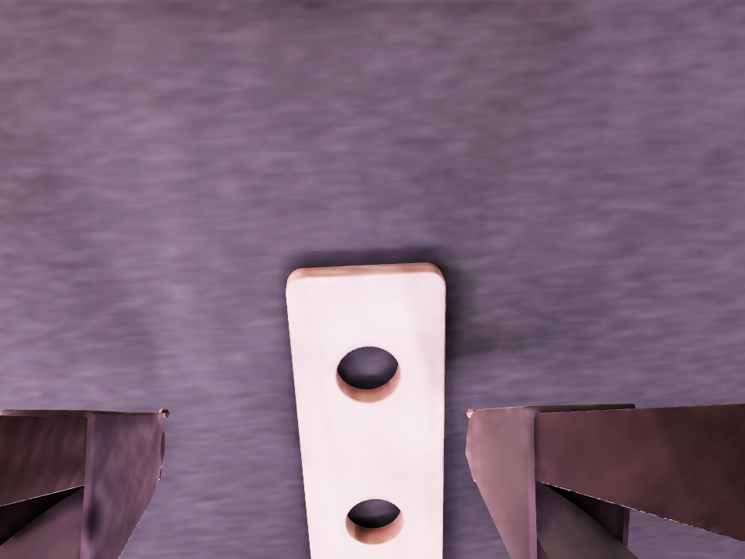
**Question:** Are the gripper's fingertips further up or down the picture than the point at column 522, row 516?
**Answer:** Up.

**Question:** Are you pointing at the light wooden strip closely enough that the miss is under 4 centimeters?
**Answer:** Yes.

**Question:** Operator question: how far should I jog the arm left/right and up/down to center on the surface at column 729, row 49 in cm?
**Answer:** 6.9 to the right; 6.5 up

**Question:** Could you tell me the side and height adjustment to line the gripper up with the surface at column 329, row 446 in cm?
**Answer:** 0.2 to the right; 1.0 down

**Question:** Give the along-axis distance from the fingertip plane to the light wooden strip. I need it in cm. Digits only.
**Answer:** 1.4

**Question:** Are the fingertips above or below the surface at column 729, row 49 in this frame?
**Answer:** Below.

